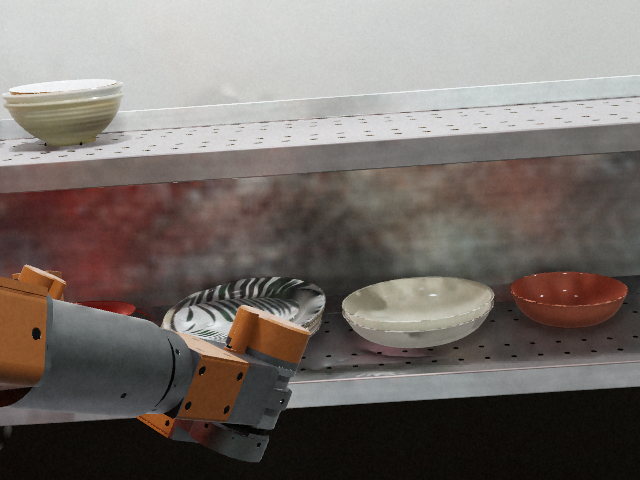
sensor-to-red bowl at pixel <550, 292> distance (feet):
5
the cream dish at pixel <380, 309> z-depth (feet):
4
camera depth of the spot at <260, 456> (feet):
2
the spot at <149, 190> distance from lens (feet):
5
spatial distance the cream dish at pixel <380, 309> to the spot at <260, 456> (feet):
2
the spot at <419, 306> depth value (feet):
5
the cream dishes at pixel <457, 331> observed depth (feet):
4
